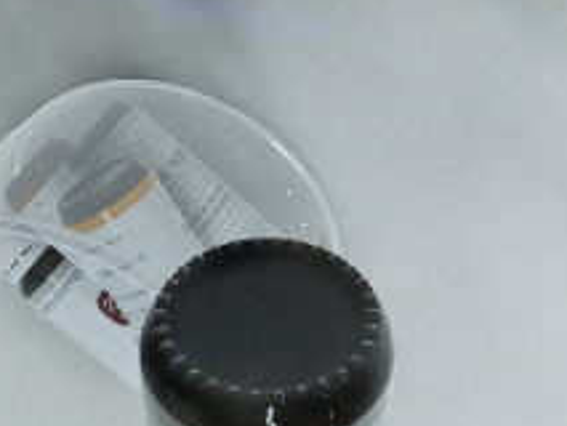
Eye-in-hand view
**what depth is pixel (501, 6) at**
22.2 cm

**what depth is pixel (54, 51) at**
26.3 cm

**what depth is pixel (499, 94) at**
23.3 cm

**what depth is pixel (251, 360) at**
9.0 cm

